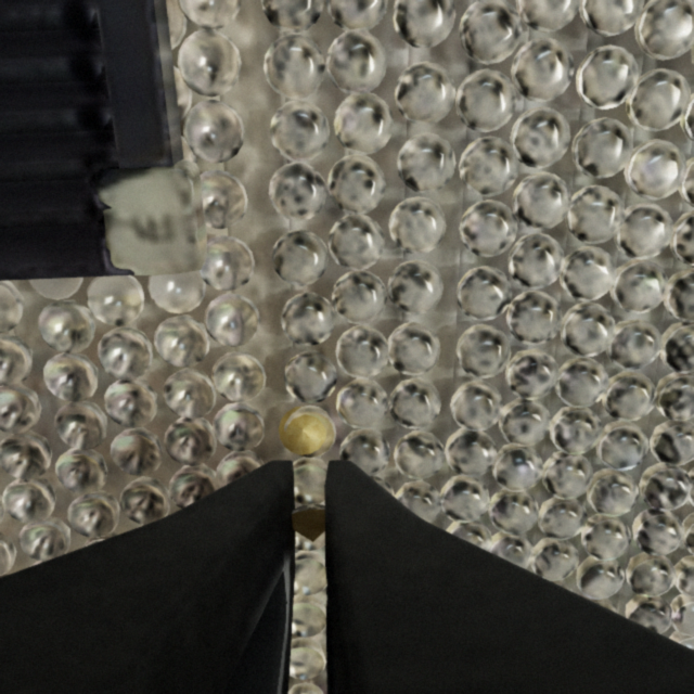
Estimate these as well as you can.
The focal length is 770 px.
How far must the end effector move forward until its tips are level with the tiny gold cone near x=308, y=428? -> 0.006 m.
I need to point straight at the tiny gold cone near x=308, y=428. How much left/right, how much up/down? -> 0.001 m left, 0.008 m up.
